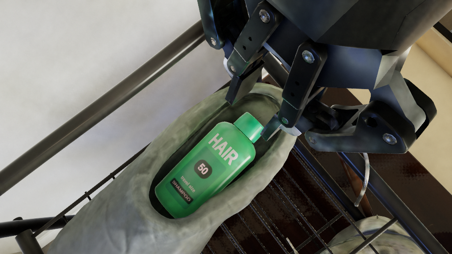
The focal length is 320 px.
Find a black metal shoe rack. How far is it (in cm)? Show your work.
Position in the image: (75, 124)
Opposite edges: (95, 100), (107, 116)
Size in pixels = sqrt((107 - 95)^2 + (116 - 100)^2) = 20 px
Physical size: about 1.3 cm
Distance from the camera = focal length * physical size / size in pixels = 320 * 1.3 / 20 = 20.8 cm
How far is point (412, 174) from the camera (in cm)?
56.8
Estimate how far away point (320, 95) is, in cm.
18.1
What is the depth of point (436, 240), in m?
0.259
